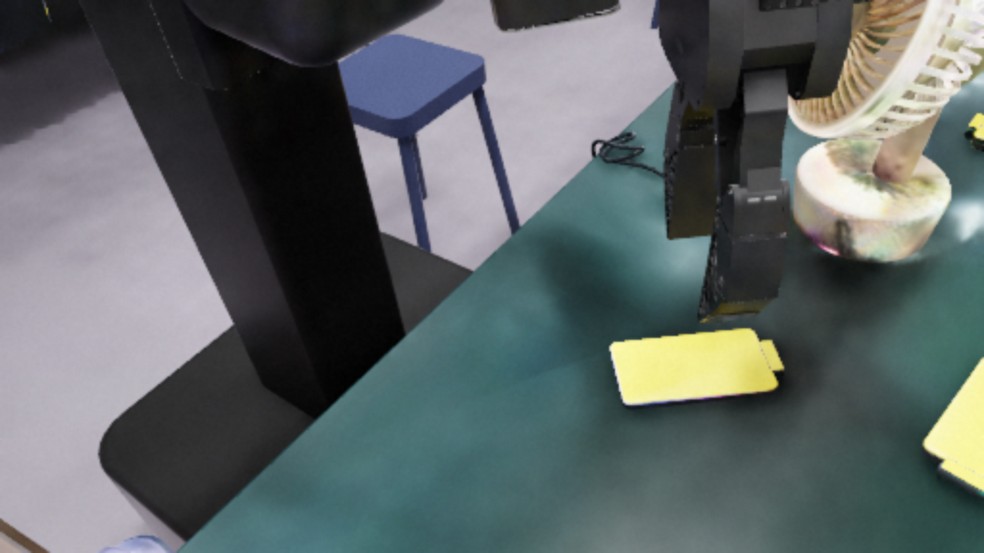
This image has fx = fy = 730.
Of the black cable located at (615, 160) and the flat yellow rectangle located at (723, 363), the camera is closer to the flat yellow rectangle.
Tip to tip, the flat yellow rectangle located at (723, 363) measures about 10.3cm.
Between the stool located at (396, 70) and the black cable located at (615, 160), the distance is 89.7cm.
